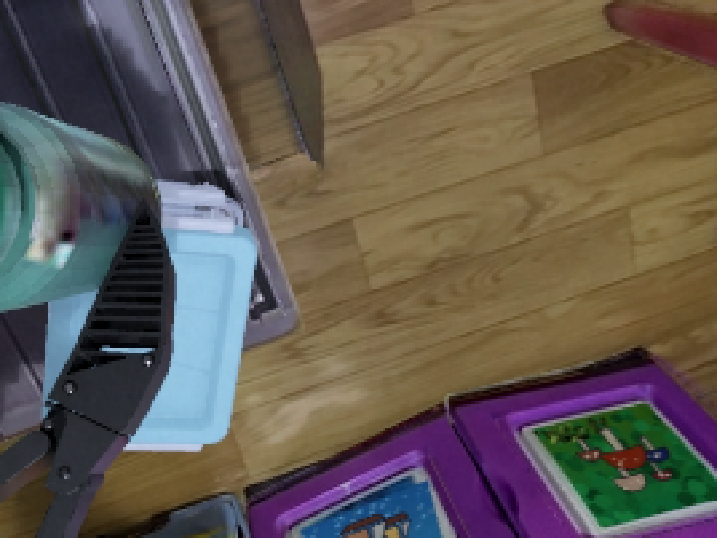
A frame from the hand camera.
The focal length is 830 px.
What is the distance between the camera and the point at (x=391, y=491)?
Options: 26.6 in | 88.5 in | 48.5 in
48.5 in
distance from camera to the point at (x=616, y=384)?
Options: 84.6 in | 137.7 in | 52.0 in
52.0 in
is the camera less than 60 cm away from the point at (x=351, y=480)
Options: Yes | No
No
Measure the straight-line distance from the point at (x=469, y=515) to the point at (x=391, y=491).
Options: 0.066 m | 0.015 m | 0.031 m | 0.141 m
0.141 m
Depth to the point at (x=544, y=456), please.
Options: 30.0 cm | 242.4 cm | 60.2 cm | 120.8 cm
120.8 cm
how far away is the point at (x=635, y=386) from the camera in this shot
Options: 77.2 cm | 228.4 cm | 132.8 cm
132.8 cm
